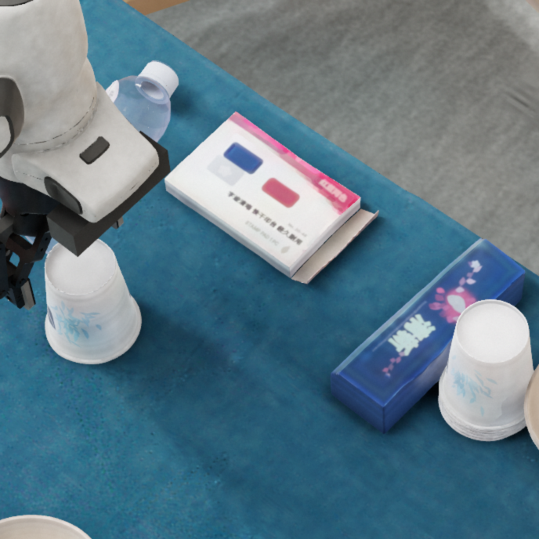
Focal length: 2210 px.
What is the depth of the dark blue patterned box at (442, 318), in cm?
168.5
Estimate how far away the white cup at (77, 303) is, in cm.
172.2
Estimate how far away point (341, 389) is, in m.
1.64
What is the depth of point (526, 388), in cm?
160.7
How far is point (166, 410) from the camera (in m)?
1.66
